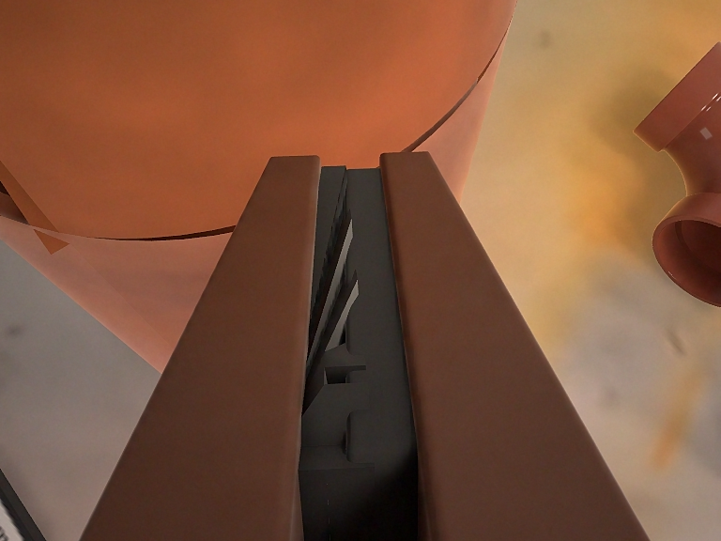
Query: Does point <87, 34> lie left or right of the jaws?
Result: left
Query: For the fingers to point straight at point <447, 7>, how much horizontal and vertical travel is needed (mm)? Leave out the unit. Positive means right and down.
Result: (11, -21)
Query: Need to align with point <268, 50>: what's my horizontal and vertical correction (mm)? Leave out the unit. Count right and down as positive.
Result: (-8, -19)
Query: Determine the axial distance between the fingertips and point <268, 50>. Give it in mm. Leave out the unit.
Result: 17
Query: how far in front of the tool tip is point <87, 34>, along the approach
Give it in mm. Leave out the unit.
Result: 10
Query: What distance is point <447, 7> from the camera at (mm)? Leave out the unit.
Result: 86
